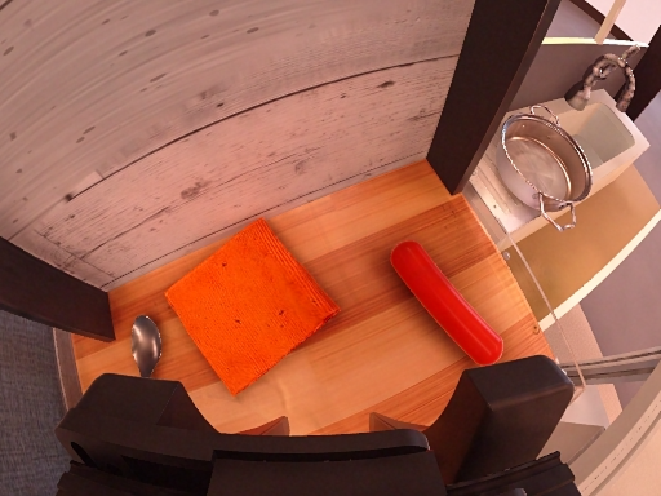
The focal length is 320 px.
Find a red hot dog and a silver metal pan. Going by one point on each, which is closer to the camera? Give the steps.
Red hot dog: pixel (411, 251), depth ≈ 22.0 cm
Silver metal pan: pixel (535, 155), depth ≈ 25.7 cm
Comparison: 22.0 < 25.7
Closer: red hot dog
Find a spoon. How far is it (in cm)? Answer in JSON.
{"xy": [149, 332], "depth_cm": 22.5}
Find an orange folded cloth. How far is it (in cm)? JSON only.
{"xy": [236, 284], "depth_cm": 23.0}
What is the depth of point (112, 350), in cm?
22.2
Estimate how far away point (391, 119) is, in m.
0.211
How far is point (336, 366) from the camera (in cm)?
21.7
